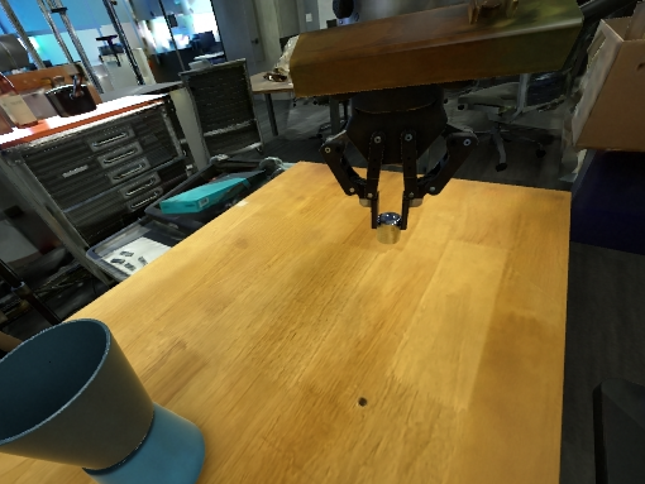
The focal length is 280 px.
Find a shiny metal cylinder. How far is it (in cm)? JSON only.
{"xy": [391, 219], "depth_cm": 32.4}
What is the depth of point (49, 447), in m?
0.153
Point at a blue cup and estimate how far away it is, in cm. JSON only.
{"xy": [175, 445], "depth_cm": 23.5}
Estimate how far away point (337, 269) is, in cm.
44.1
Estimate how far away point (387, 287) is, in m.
0.397
